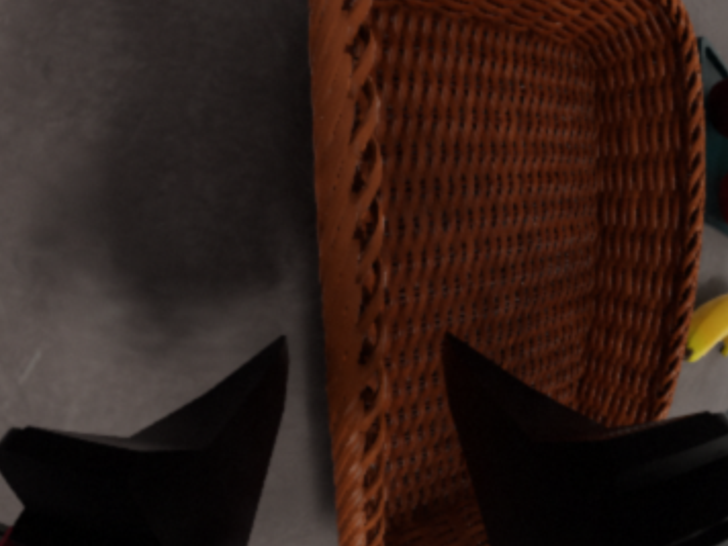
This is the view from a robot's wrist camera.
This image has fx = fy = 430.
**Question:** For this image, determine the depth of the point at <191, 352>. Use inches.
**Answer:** 5.6 in.

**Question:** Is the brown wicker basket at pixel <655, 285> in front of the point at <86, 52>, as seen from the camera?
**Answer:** No.

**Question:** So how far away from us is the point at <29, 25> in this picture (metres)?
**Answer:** 0.093 m.

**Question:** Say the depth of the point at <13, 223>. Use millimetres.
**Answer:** 107 mm.

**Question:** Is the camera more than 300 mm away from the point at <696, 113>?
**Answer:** No.

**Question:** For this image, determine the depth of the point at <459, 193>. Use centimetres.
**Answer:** 16.7 cm.

